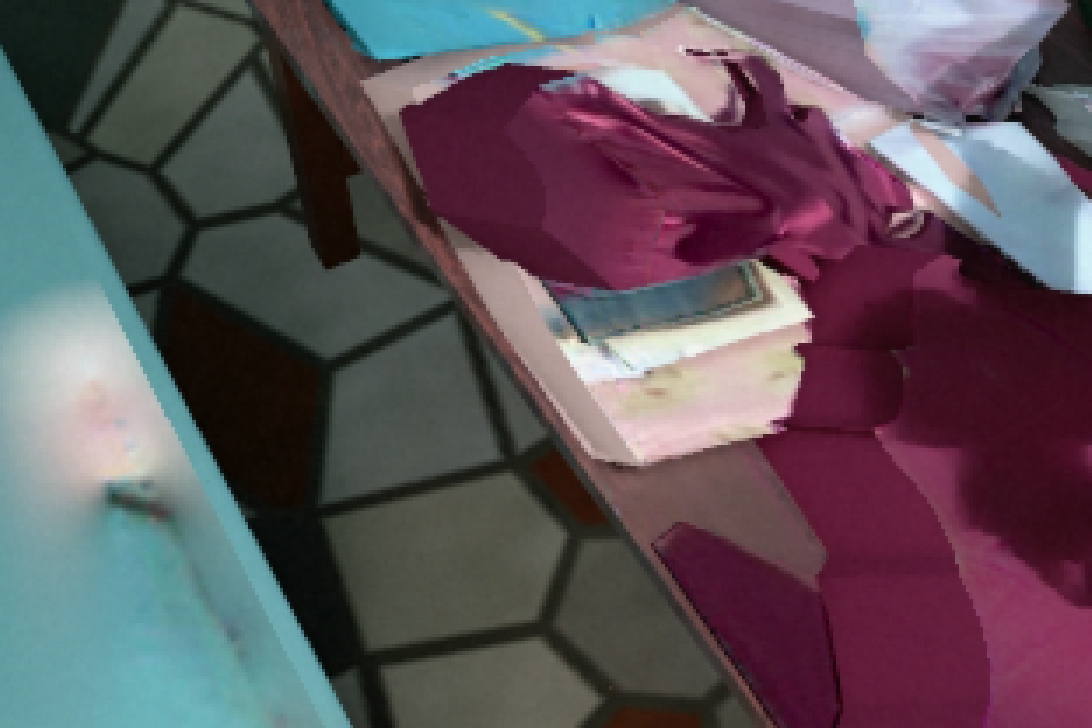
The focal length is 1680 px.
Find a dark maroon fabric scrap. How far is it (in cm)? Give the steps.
Pixel: (743, 582)
Edges: (735, 666), (825, 605)
Size in the image = √((825 − 735)² + (666 − 605)²) = 109 px
Real size ≈ 7.7 cm
Depth = focal length × real size / size in the image = 1680 × 7.7 / 109 = 118.7 cm
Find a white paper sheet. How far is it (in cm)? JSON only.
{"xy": [1023, 180], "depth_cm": 135.7}
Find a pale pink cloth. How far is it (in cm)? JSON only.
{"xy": [656, 432], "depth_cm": 120.6}
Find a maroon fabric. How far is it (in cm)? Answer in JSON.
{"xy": [568, 180], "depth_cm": 127.7}
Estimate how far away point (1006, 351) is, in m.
1.205
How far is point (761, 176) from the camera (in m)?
1.295
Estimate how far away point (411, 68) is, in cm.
141.6
